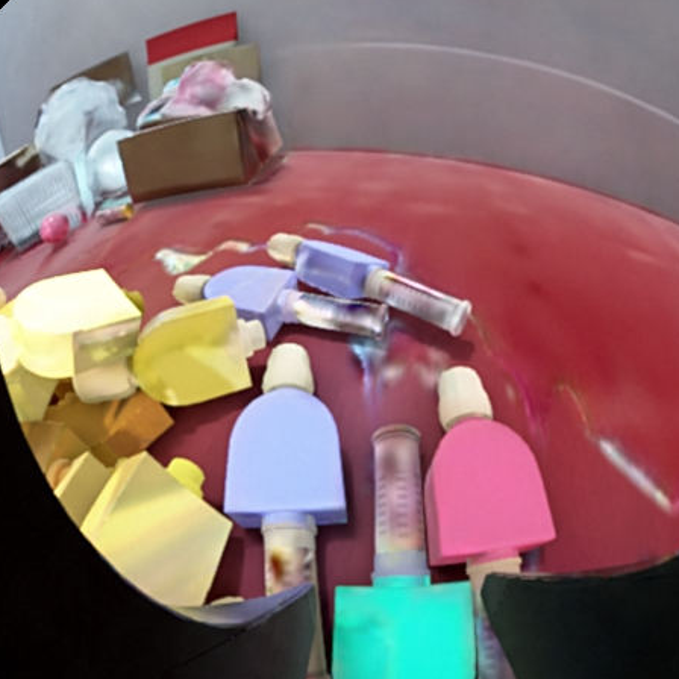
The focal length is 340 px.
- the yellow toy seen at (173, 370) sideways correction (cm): left by 11.1
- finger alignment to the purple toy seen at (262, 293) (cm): left by 7.8; up by 9.0
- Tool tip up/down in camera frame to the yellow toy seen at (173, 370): up
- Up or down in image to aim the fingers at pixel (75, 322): up
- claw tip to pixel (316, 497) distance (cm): 4.9
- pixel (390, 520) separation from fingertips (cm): 3.3
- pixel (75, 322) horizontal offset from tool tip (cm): left by 14.0
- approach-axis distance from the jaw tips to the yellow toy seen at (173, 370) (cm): 7.8
